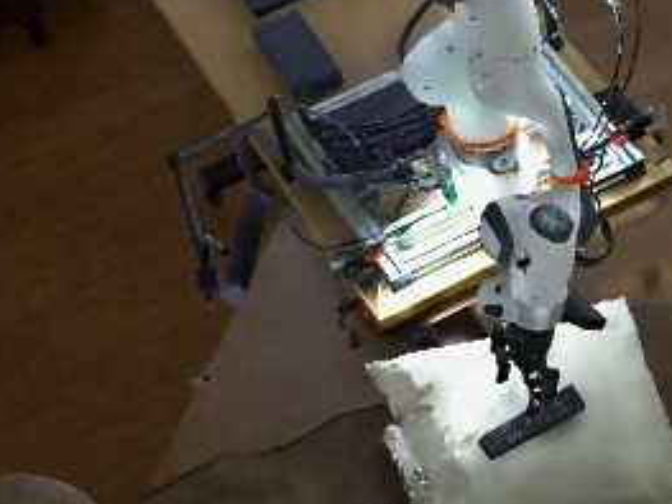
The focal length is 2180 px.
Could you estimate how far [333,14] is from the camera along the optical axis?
424.6cm

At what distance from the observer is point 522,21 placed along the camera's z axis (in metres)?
3.154

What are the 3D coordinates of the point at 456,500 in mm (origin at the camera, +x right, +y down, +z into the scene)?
(189, 394, 3450)

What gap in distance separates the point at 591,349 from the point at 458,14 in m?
0.591

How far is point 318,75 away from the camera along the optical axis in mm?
4079

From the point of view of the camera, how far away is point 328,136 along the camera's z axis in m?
3.942

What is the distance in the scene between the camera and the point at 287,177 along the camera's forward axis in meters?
3.965

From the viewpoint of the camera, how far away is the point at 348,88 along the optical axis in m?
4.105

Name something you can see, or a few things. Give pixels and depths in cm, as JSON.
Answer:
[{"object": "dark grey remote control", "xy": [496, 441], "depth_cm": 345.0}]

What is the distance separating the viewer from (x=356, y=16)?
423.1 cm

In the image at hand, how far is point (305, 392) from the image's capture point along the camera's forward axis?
4.588m

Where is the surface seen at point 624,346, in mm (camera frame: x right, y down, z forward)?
(477, 156, 3581)
